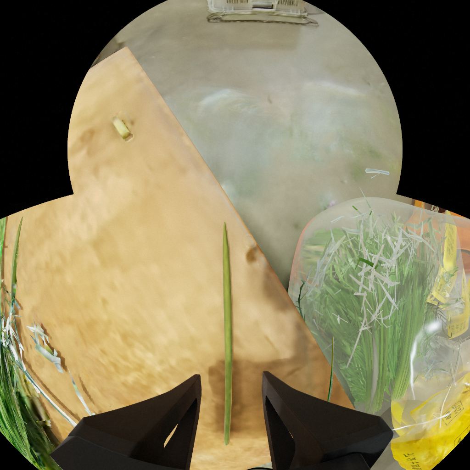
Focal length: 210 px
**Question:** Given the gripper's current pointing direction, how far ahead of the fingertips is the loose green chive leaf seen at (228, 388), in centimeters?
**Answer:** 1.2

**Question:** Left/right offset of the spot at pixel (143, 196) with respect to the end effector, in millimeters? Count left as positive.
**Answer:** 55

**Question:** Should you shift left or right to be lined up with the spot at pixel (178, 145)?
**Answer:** left

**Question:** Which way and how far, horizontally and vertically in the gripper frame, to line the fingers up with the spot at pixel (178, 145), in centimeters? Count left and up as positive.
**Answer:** (3.4, 13.9)

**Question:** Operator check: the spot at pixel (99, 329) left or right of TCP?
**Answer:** left

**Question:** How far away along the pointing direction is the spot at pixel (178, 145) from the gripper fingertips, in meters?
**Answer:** 0.028

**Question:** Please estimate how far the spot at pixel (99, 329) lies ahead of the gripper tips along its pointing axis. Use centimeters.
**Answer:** 1.6

